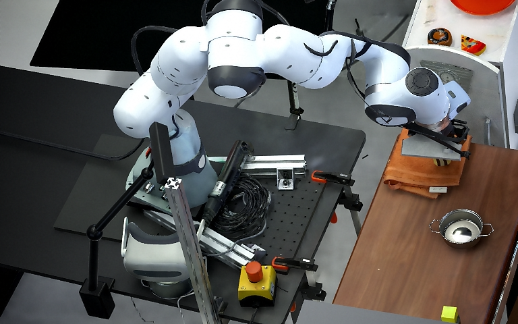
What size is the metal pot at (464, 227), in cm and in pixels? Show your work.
Actual size ≈ 9.9 cm
Opposite edges: (446, 244), (474, 212)
Size in the image = √((474 - 446)² + (244 - 212)²) = 43 px
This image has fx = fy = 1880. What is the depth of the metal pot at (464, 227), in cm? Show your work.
Distance from the camera = focal length · actual size / size in the image = 1880 · 9.9 / 43 = 432.8 cm
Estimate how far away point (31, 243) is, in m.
4.532
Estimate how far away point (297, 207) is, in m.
4.443
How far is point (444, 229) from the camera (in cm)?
428.3
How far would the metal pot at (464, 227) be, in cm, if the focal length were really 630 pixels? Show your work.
Distance from the camera = focal length · actual size / size in the image = 630 · 9.9 / 43 = 145.0 cm
